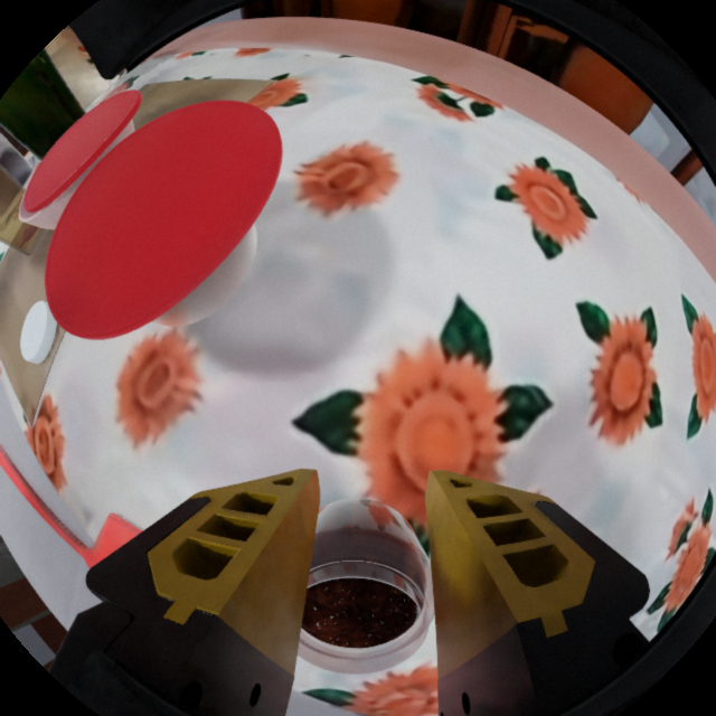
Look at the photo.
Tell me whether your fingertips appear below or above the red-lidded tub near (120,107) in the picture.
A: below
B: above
A
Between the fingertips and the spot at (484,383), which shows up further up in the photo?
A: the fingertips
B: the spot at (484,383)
B
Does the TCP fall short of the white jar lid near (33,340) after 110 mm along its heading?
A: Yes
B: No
B
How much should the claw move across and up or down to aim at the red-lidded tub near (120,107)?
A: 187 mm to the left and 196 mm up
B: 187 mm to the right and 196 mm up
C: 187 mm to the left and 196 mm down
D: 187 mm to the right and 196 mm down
A
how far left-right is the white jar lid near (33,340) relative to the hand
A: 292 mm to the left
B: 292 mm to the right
A
